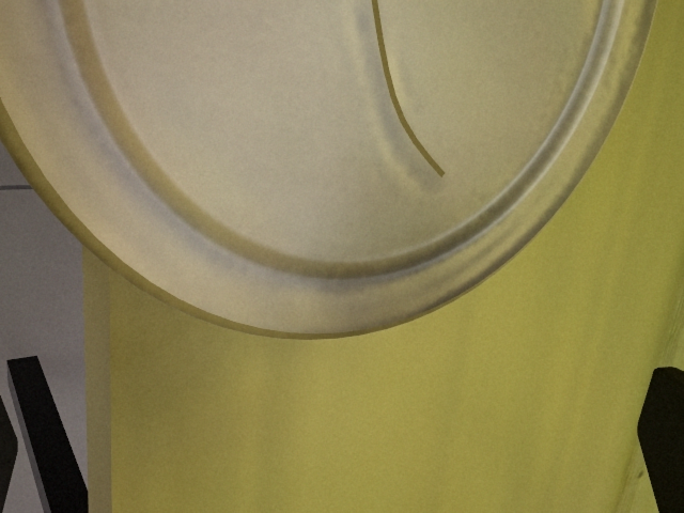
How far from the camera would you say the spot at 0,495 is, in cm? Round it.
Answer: Approximately 11 cm.
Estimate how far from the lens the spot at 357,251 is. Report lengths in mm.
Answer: The camera is 77 mm from the spot at 357,251.
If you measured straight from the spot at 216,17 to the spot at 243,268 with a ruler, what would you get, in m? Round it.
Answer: ~0.02 m
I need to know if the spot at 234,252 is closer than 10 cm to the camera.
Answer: yes
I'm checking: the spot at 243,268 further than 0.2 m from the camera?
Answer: no
